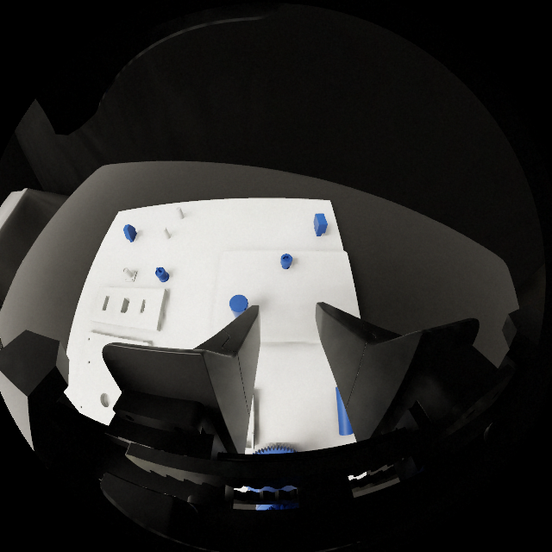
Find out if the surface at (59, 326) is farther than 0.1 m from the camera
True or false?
True

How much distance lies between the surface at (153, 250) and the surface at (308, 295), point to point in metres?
About 0.215 m

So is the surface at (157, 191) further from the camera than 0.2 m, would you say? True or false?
True

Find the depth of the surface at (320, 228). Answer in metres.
About 0.252 m

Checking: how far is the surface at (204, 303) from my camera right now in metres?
About 0.217 m

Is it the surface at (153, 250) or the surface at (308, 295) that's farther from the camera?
The surface at (153, 250)

